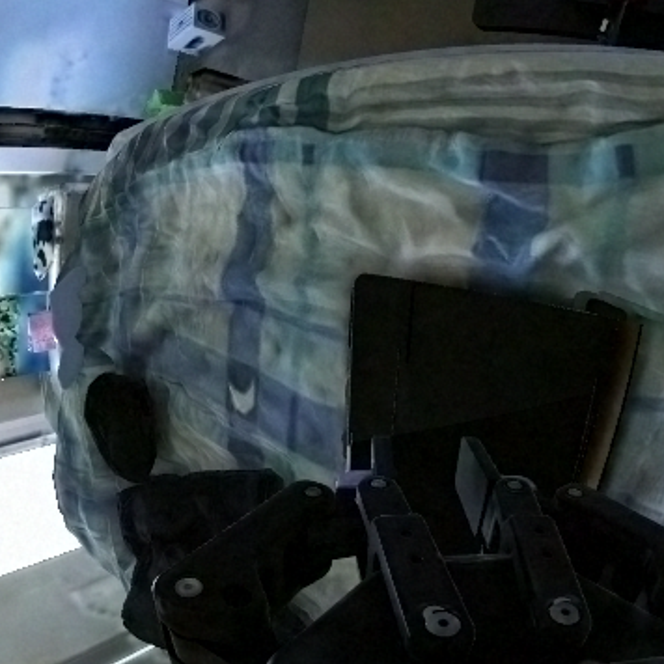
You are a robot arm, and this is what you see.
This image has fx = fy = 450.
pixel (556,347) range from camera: 11.6 in
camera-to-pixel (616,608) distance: 2.6 in
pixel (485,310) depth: 12.7 in
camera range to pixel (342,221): 16.0 in
